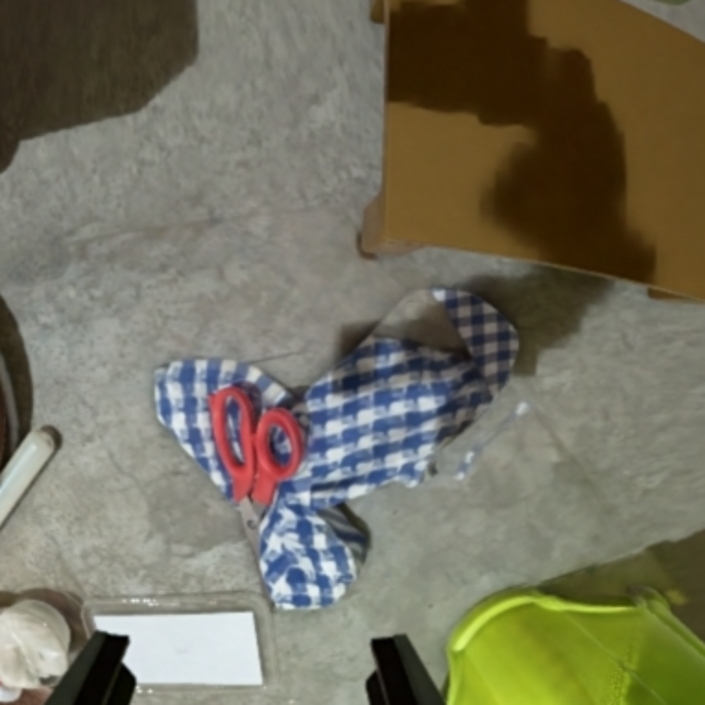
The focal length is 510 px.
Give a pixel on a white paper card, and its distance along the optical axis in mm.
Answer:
(235, 650), 427 mm

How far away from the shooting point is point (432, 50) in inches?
12.91

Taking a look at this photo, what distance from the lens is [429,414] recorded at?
38.9cm

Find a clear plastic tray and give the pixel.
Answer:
(205, 604)

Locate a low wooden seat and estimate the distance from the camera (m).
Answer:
(589, 139), 0.352 m

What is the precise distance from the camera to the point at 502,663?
39.5 centimetres

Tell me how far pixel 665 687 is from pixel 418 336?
0.364 m

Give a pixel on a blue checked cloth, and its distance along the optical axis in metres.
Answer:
(381,425), 0.390 metres

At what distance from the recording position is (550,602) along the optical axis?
45.3 centimetres

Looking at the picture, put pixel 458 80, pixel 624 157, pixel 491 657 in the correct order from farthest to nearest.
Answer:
pixel 491 657
pixel 624 157
pixel 458 80

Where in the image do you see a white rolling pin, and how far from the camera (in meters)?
(6, 482), 0.362 meters

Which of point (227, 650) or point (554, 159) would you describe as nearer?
point (554, 159)

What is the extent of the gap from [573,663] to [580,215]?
36.1 centimetres

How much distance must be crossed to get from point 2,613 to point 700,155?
786 mm

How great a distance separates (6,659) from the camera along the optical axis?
35.3 cm

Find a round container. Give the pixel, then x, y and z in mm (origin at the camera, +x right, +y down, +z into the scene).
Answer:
[59,628], at (-276, 264, 380)

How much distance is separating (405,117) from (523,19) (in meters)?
0.147

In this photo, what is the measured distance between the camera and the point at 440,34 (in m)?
0.328

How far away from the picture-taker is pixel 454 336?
40.8 centimetres

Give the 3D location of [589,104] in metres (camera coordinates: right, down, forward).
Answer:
(0.194, -0.199, 0.350)

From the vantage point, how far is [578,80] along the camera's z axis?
34.7 cm

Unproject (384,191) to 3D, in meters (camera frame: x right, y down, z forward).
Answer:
(0.024, -0.108, 0.333)
